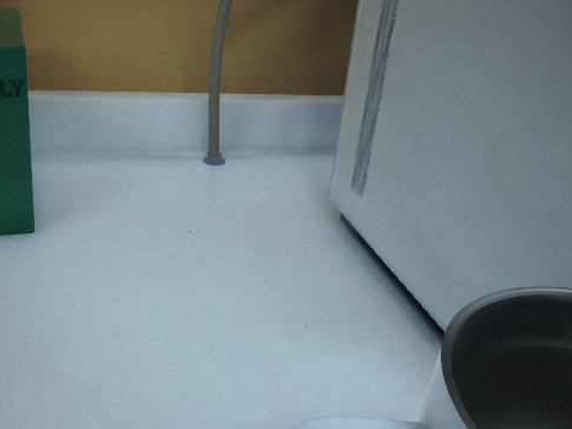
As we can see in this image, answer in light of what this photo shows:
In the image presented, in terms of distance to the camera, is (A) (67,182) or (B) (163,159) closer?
(A) (67,182)

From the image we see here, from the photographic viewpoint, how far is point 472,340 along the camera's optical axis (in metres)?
0.155

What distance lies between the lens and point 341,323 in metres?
0.361

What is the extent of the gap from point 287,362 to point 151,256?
122 mm

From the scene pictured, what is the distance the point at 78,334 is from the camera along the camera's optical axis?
327 mm

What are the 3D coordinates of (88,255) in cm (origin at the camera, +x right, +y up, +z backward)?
(-11.9, -2.5, -39.4)

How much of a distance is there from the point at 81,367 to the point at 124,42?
296 mm

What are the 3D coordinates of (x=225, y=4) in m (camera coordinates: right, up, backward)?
(-0.043, 0.150, -0.468)

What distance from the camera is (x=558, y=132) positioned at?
0.838 feet

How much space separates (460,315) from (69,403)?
0.661 feet

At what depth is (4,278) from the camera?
0.363 m

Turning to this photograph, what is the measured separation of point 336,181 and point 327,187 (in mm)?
72

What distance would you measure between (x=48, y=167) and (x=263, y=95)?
0.188 metres

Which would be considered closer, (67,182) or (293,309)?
(293,309)

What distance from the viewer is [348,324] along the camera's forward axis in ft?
1.184

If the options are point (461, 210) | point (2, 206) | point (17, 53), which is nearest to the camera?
point (461, 210)

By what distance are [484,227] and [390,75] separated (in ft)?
0.391

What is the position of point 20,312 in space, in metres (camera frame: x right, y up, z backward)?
(-0.136, -0.051, -0.337)

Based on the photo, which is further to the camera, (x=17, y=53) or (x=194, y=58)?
(x=194, y=58)

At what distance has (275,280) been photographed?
0.393 meters

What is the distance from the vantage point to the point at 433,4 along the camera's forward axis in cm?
33.4

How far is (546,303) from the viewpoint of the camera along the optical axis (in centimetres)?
16.1

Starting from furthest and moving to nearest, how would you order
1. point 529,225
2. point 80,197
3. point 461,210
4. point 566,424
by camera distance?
1. point 80,197
2. point 461,210
3. point 529,225
4. point 566,424
